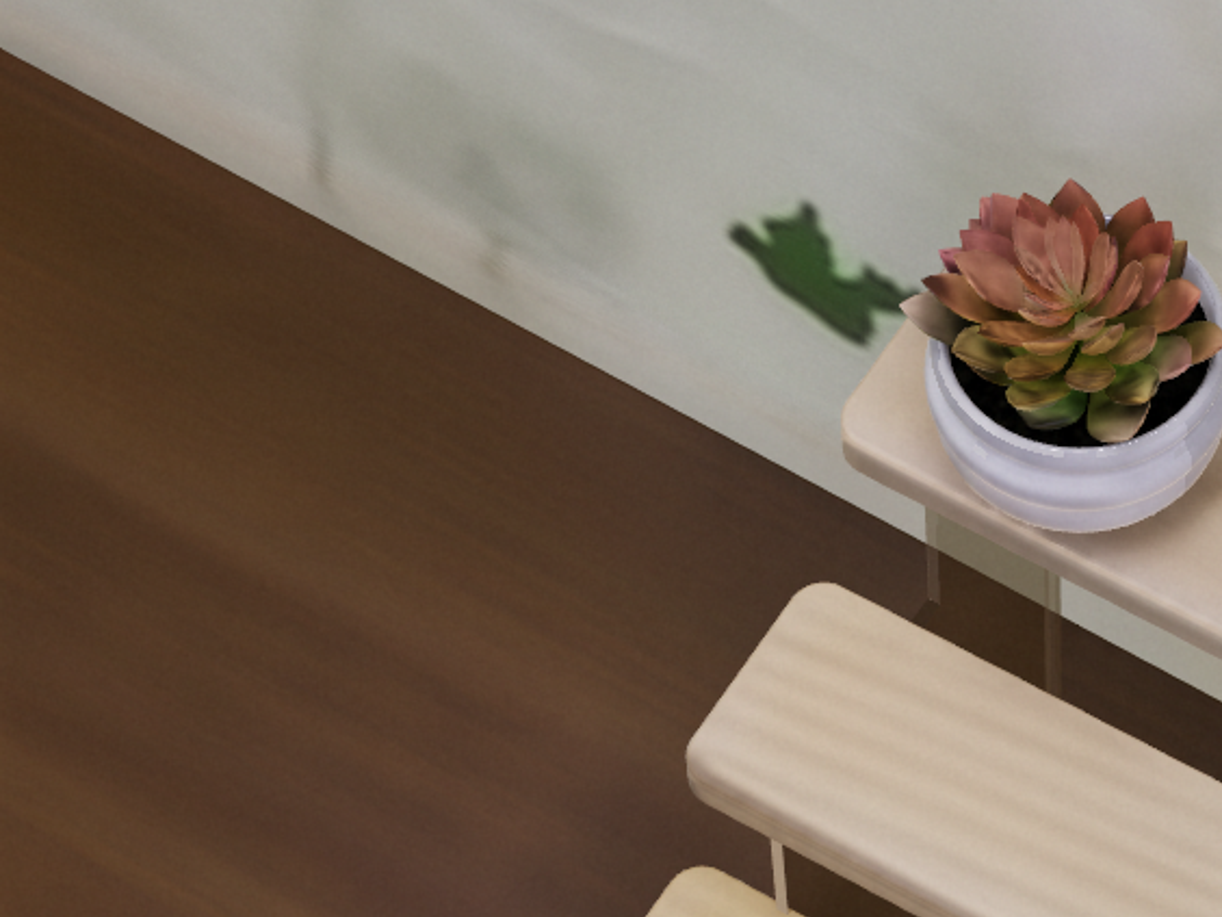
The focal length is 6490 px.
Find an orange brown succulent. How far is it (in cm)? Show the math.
Pixel: (1043, 328)
Opposite edges: (1030, 195), (1126, 526)
Span in pixels = √((1126 - 1030)² + (526 - 195)²) = 345 px
Real span ≈ 6.8 cm
Distance from the camera = focal length · real span / span in pixels = 6490 · 6.8 / 345 = 127.9 cm
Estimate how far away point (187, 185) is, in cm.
156.3
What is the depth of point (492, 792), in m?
1.47
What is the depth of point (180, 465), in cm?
152.2
